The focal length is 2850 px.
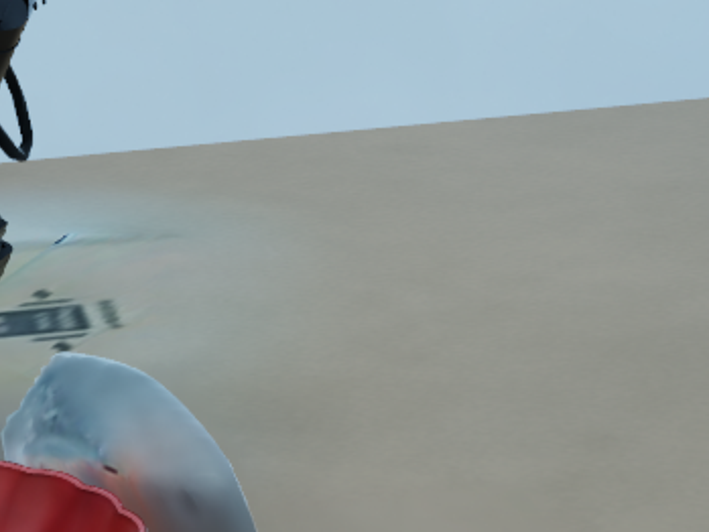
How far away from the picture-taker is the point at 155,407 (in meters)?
1.212

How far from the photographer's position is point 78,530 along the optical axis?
1.144m

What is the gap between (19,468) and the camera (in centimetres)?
117.3

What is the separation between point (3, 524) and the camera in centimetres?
117.0

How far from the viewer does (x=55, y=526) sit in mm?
1154

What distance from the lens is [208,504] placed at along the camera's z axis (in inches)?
46.31
